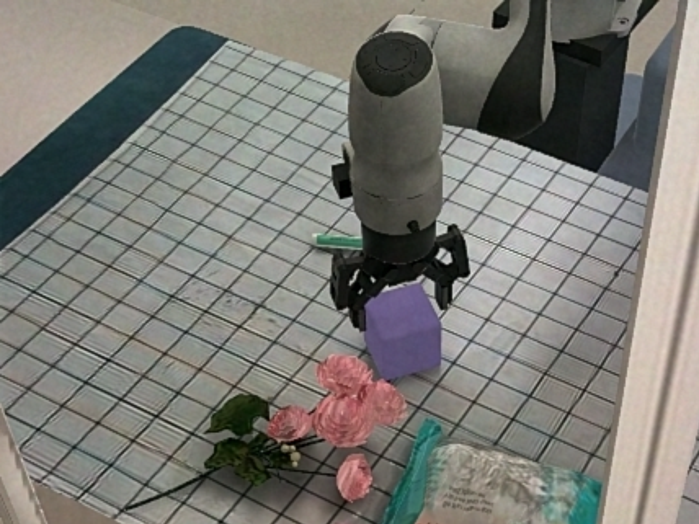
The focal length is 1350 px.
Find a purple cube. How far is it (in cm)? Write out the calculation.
Location: (399, 350)
Edges: (390, 288), (414, 372)
Size in pixels = √((414 - 390)² + (372 - 288)²) = 87 px
Actual size ≈ 9.5 cm
Distance = focal length · actual size / size in pixels = 1350 · 9.5 / 87 = 147.4 cm
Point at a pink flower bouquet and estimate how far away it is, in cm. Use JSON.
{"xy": [239, 413], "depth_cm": 140.6}
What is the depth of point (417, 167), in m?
1.24
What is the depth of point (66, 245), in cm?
161.8
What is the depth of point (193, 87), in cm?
180.8
